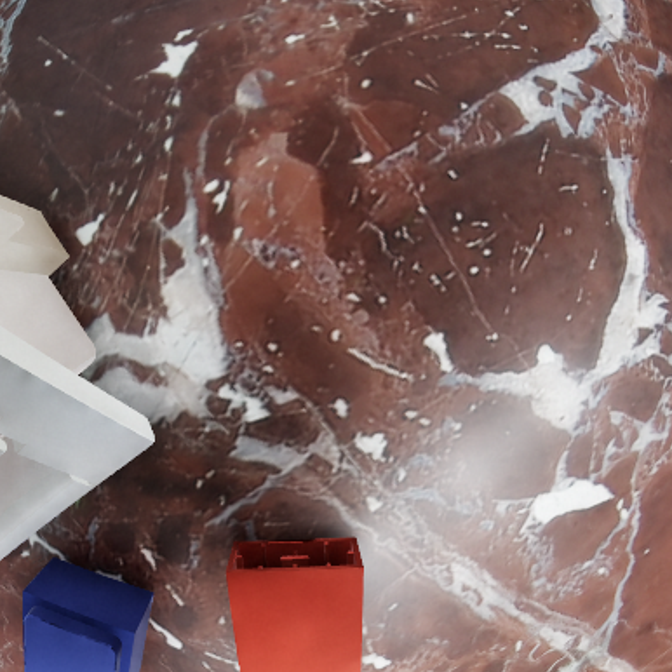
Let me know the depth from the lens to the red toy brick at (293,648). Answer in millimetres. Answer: 97 millimeters.
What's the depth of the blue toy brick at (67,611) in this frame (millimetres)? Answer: 89 millimeters.
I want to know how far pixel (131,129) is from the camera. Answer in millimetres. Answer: 105 millimeters.
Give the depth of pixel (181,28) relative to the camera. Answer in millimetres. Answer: 105 millimeters.
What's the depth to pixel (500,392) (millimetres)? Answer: 115 millimeters.
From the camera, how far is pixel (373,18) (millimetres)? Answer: 108 millimeters.
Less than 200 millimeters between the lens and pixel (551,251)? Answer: Yes.
